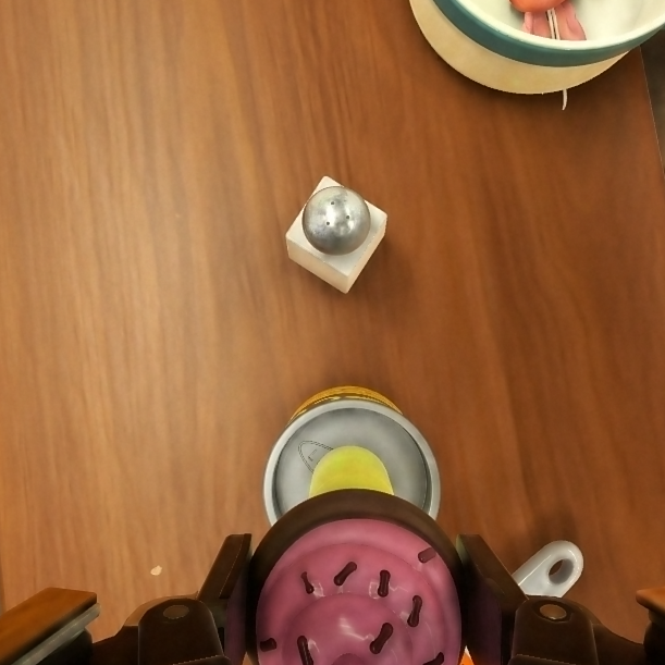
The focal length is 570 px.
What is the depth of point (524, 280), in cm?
27.6
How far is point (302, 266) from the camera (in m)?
0.28
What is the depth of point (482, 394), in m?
0.27
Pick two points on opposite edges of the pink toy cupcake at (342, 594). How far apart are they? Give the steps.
Real span ≈ 4.8 cm
Edge pixels: (247, 594), (466, 594)
Span in the image = 466 − 247 = 219 px
